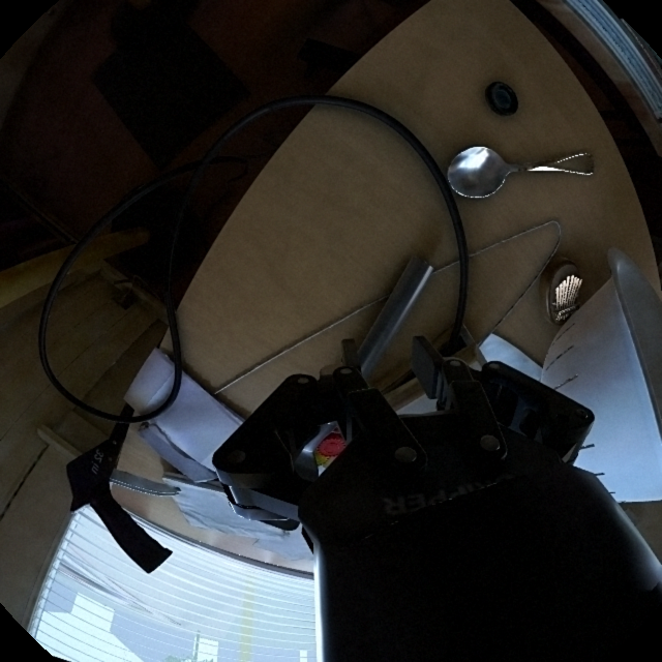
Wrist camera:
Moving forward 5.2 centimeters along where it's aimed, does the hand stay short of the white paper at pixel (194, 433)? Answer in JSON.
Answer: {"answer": true}
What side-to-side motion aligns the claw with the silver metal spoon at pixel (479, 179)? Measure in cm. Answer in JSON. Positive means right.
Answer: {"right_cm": 8.9}
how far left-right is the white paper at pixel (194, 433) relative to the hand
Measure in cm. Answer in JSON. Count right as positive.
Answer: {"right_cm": -17.4}
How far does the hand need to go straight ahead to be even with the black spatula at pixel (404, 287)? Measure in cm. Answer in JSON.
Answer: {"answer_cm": 5.5}
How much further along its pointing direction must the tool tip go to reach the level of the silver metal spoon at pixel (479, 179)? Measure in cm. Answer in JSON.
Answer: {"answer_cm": 6.5}
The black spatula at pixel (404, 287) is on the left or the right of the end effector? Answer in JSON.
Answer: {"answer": "right"}
